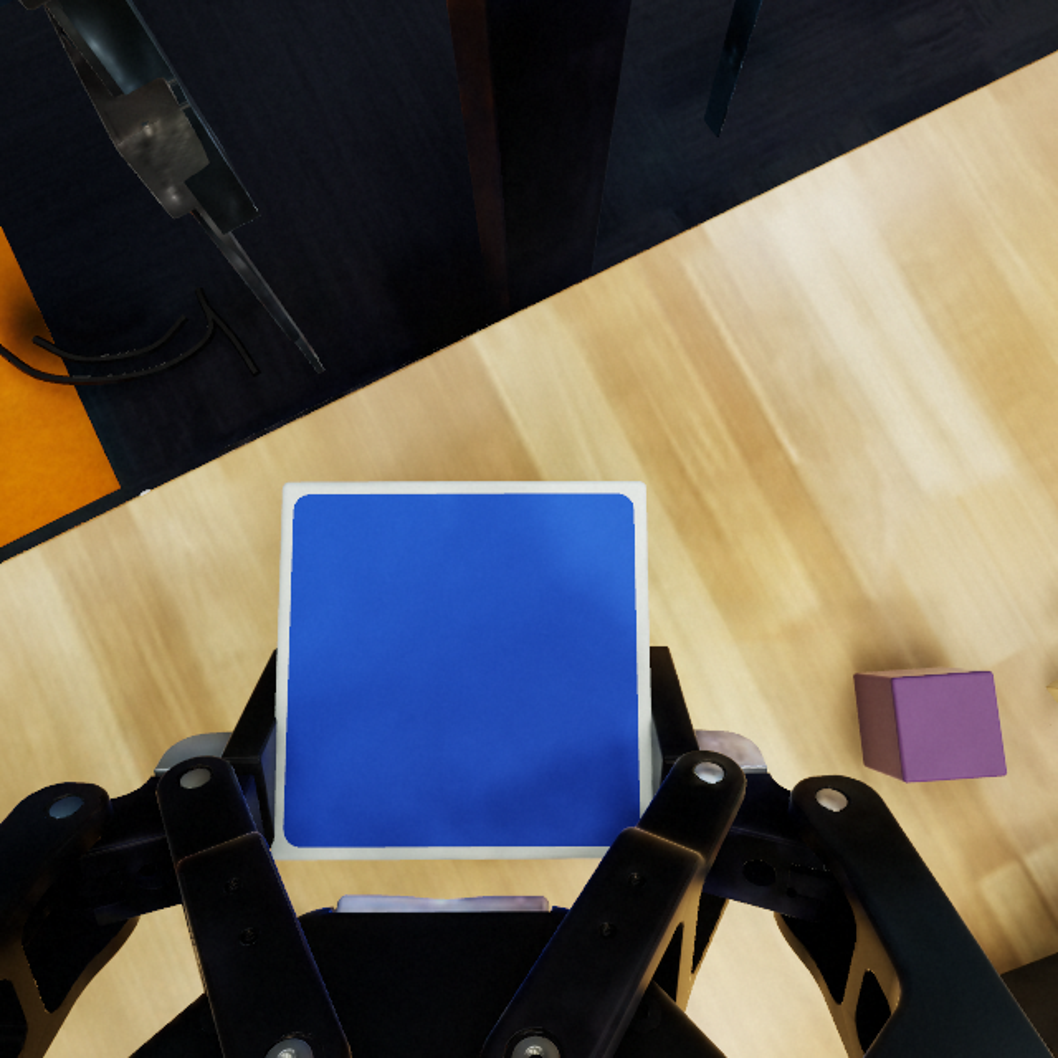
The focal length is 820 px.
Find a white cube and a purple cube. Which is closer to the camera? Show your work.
White cube: pixel (415, 630), depth ≈ 15.4 cm
Purple cube: pixel (951, 719), depth ≈ 19.7 cm
Comparison: 15.4 < 19.7
Closer: white cube
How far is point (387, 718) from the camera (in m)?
0.152
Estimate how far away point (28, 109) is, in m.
1.028
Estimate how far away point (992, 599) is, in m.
0.227
